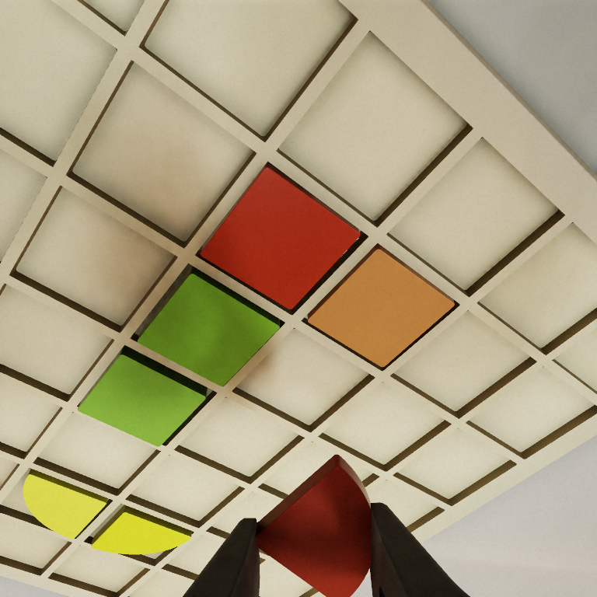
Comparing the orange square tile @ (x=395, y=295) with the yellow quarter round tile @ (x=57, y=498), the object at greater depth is the yellow quarter round tile.
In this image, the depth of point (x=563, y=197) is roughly 10.8 centimetres.
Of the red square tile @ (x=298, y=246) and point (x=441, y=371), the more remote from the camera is point (x=441, y=371).
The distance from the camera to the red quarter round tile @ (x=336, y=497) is 9.8 centimetres.
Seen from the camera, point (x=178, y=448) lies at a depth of 15.1 centimetres.
